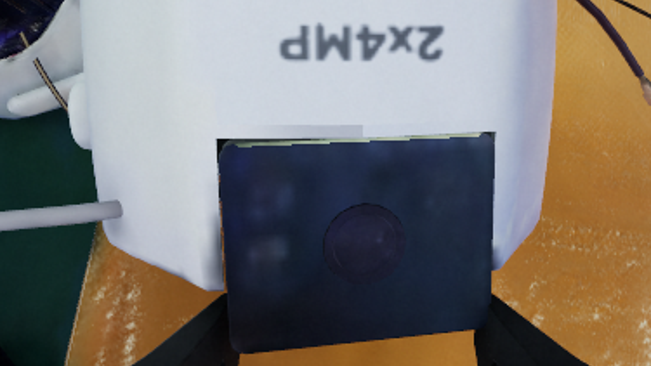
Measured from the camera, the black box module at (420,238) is 10 centimeters away.
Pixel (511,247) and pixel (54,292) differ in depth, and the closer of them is pixel (511,247).
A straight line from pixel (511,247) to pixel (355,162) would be 4 centimeters long.
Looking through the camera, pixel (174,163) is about 10 centimeters away.
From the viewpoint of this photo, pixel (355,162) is 10 centimeters away.
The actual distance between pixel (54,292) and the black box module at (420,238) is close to 28 centimeters.
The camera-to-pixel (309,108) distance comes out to 10 centimeters.
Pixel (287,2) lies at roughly 9 centimeters from the camera.
